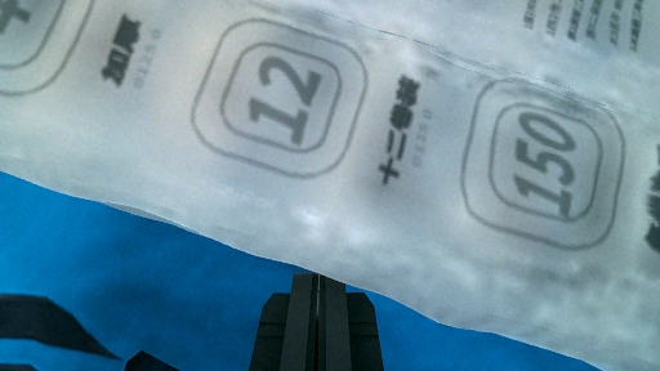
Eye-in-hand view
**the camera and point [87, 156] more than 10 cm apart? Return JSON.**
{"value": false}

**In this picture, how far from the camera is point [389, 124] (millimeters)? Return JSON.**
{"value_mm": 89}

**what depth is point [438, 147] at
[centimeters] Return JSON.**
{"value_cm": 8.8}

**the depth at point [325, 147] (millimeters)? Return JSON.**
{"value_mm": 86}

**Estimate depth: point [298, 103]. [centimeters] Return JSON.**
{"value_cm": 8.8}

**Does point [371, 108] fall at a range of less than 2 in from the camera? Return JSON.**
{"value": false}

